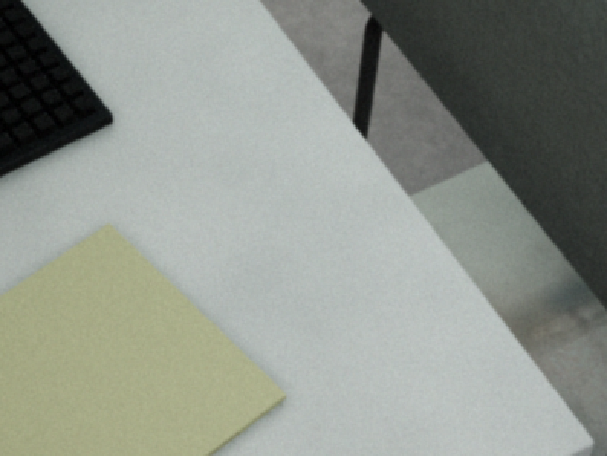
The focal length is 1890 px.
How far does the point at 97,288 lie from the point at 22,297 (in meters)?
0.059

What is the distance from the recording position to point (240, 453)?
4.665ft

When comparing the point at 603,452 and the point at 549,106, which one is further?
the point at 603,452

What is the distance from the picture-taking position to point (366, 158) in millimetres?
1595

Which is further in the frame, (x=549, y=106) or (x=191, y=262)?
(x=549, y=106)

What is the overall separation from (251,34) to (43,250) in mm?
290

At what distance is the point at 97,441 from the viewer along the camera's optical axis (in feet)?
4.638

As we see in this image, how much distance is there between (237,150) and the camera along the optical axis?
159.3 cm

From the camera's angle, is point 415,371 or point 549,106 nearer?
point 415,371

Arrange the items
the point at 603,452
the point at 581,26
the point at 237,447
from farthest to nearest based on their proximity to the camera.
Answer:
the point at 603,452 > the point at 581,26 > the point at 237,447

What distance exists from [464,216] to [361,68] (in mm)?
354

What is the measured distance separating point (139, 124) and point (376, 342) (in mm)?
289

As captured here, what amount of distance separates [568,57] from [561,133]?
11.1 centimetres

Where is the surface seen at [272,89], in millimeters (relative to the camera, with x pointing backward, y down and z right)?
(-1634, -119, -26)

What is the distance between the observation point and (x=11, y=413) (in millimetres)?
1424

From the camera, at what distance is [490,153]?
6.500 ft

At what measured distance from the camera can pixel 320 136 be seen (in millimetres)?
1606

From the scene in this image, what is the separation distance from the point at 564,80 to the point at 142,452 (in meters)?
0.570

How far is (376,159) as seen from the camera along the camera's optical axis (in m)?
1.595

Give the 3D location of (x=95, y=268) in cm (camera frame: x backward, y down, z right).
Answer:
(-150.6, 3.2, -16.5)

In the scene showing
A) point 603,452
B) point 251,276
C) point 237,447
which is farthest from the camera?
point 603,452

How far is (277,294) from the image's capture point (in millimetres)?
1509

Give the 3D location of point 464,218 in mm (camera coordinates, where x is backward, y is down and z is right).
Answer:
(-2479, -13, 211)
